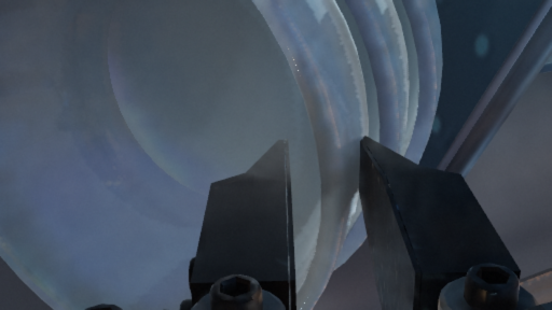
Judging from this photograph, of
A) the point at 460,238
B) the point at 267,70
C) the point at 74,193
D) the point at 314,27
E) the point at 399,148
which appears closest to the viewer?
the point at 460,238

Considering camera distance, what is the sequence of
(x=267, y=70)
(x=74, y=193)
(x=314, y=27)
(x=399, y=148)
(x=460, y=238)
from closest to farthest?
(x=460, y=238)
(x=314, y=27)
(x=399, y=148)
(x=267, y=70)
(x=74, y=193)

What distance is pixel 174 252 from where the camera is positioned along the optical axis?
7.11 inches

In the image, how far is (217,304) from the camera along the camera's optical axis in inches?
2.47

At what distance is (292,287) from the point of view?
0.07 metres

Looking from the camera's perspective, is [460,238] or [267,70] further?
[267,70]

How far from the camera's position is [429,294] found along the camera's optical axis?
0.244ft

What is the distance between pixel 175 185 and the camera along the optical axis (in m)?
0.19

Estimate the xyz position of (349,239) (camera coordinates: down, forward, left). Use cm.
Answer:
(1.9, 14.9, -1.7)

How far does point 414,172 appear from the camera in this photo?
0.10m

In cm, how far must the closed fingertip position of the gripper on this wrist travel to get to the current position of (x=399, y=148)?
1.8

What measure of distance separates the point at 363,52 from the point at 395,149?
49mm

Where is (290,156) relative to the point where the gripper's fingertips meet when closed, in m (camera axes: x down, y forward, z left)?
(0.002, 0.035, 0.006)

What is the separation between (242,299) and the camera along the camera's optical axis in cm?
6.3

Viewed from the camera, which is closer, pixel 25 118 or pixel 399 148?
pixel 399 148

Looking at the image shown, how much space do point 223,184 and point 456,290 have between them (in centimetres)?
4.0

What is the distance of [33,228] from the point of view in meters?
0.17

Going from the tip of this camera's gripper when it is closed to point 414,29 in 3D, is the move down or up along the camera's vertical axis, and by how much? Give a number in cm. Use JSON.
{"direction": "up", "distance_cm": 2.8}

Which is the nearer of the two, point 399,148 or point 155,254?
point 399,148

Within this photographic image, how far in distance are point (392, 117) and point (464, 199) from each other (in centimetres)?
4.5

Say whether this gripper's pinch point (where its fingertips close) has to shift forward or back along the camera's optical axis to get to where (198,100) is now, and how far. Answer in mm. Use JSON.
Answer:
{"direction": "forward", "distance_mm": 46}

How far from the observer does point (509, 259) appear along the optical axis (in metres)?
0.07

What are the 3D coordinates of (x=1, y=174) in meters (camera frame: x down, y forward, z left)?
(0.005, 0.174, 0.074)

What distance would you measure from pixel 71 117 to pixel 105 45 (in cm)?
2.3

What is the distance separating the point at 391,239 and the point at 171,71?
10.7 cm

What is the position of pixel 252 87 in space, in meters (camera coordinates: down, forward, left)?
(-0.018, 0.168, 0.006)
